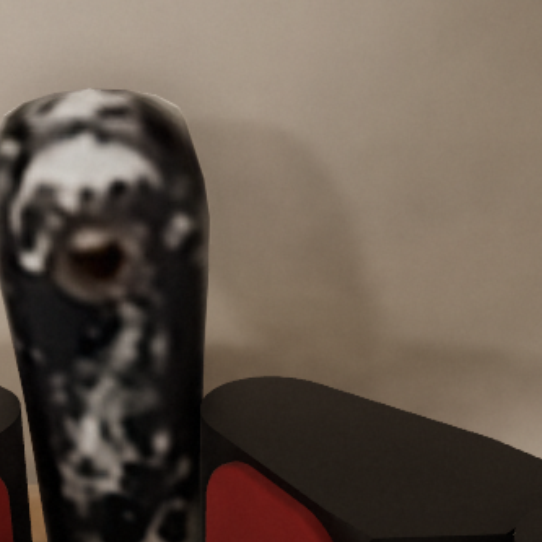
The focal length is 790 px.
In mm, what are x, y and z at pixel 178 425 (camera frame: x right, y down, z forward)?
(-15, 26, 130)

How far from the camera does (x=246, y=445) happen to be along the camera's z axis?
117 millimetres

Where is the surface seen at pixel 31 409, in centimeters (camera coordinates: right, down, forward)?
(-4.0, 2.3, 12.7)

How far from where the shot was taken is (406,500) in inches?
4.13

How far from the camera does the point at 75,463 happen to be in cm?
12.9

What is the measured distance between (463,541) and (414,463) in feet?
0.06

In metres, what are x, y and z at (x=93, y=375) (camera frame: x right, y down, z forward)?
(-0.028, 0.017, 0.123)

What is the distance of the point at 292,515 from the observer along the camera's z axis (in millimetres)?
104

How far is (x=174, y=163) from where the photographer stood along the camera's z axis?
4.59 inches

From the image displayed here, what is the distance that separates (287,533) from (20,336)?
2.04 inches

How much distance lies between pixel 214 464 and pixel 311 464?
1.8 cm

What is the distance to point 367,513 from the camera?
101mm

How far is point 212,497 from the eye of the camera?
0.12 m

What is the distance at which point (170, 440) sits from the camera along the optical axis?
5.10 inches

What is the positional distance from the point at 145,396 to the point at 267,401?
2.0 centimetres

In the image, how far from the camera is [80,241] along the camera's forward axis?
0.381 feet

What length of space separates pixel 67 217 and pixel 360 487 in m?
0.06
